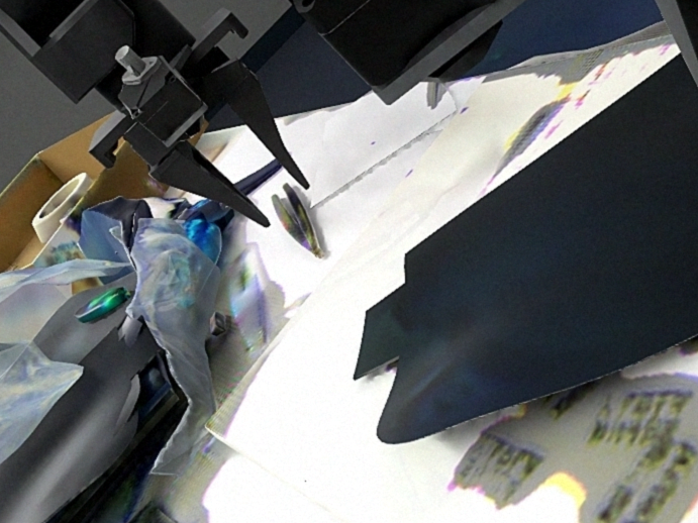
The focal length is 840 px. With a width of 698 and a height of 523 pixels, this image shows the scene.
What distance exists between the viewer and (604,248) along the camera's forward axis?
0.268 metres

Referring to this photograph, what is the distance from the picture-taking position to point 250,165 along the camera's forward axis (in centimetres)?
70.6

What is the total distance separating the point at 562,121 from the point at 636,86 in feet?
0.120

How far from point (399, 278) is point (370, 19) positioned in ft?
0.811

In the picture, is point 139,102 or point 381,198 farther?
point 381,198

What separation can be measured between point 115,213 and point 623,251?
411 millimetres

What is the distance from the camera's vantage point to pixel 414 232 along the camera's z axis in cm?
37.6

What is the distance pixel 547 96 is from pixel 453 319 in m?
0.137

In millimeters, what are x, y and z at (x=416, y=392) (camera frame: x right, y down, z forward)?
(21, 41, 264)

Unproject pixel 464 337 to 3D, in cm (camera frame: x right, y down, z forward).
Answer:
(3.8, 2.5, 27.9)

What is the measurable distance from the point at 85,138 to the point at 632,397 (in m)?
0.931

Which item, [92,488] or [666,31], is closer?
[666,31]

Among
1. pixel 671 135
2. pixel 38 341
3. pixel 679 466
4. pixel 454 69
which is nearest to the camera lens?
pixel 454 69

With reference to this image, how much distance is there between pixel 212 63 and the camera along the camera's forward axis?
469 mm

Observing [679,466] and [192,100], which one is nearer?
[679,466]

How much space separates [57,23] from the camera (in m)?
0.424

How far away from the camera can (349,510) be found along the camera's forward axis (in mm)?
267

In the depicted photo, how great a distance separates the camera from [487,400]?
230mm

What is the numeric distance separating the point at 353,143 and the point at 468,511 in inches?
13.76

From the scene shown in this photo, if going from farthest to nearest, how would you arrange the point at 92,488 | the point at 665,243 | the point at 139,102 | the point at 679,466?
1. the point at 92,488
2. the point at 139,102
3. the point at 665,243
4. the point at 679,466

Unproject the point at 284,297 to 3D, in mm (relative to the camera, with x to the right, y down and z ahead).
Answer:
(-35, 19, 452)

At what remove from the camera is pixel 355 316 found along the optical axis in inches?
14.11

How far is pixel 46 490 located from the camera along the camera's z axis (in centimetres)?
38.9
